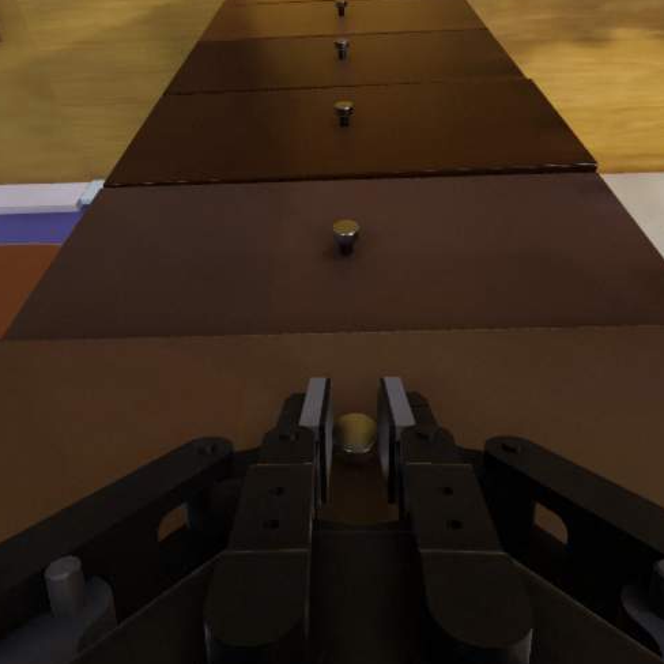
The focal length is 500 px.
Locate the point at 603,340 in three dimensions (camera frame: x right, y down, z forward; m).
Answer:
(0.110, 0.004, 0.203)

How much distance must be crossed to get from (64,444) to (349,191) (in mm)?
239

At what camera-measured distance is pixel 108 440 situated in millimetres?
178

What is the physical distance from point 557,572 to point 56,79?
1.28 meters

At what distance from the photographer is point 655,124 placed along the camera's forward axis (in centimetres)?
111.8

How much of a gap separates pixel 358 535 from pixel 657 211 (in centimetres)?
123.1

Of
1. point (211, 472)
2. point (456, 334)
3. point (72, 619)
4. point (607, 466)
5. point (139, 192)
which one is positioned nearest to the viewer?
point (72, 619)

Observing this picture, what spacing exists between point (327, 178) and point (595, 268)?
18.6 cm

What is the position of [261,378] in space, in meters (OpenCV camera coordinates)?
(-0.027, 0.018, 0.196)

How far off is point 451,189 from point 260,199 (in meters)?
0.13

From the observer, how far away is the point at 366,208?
1.072ft

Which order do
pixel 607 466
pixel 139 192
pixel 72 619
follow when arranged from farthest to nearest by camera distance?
pixel 139 192, pixel 607 466, pixel 72 619

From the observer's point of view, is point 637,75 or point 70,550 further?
point 637,75

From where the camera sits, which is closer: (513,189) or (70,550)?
(70,550)

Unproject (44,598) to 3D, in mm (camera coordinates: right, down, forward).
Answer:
(-44, 41, 77)

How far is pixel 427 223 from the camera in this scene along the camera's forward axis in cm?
31.2

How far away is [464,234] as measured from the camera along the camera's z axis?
0.30 m

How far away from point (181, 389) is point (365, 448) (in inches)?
3.16

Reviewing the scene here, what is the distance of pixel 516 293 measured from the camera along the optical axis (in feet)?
0.86

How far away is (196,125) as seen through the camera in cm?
43.1

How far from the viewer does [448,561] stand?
0.216ft

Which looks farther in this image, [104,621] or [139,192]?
[139,192]

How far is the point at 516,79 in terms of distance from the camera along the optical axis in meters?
0.47
